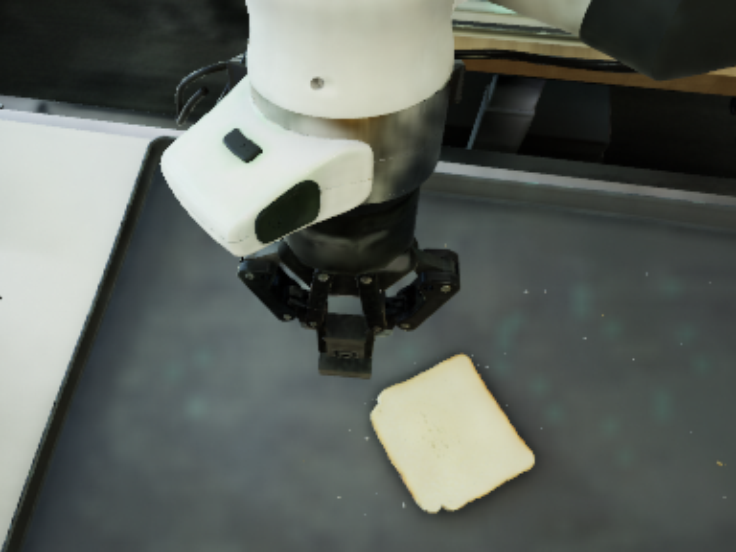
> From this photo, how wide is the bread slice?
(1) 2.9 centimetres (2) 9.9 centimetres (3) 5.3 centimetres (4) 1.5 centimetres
2
